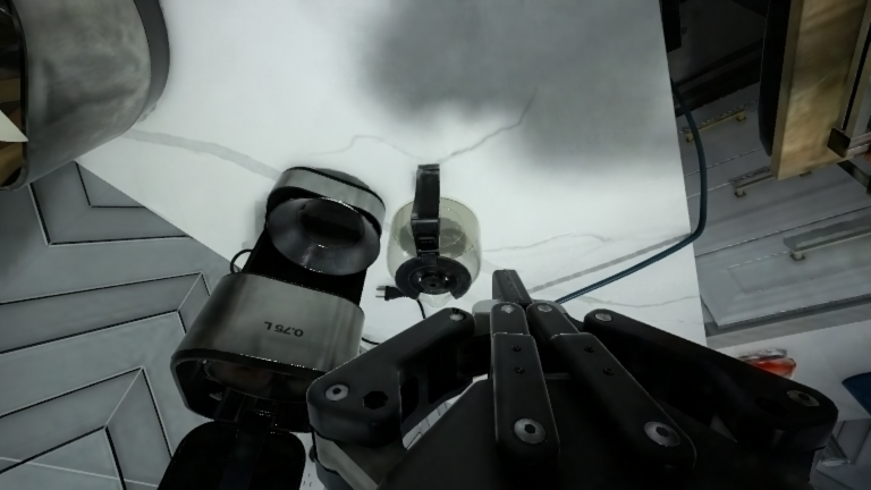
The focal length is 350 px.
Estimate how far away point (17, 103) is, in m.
0.338
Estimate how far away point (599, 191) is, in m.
0.444
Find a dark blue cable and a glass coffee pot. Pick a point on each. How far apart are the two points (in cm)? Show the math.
Dark blue cable: pixel (699, 148), depth ≈ 57.0 cm
Glass coffee pot: pixel (440, 233), depth ≈ 40.2 cm
Offset in the image plane ≈ 44.8 cm
Depth offset = 57.0 − 40.2 = 16.8 cm
Straight-line distance = √(offset in the image plane² + depth offset²) = √(44.8² + 16.8²) = 47.8 cm
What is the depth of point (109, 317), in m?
0.413
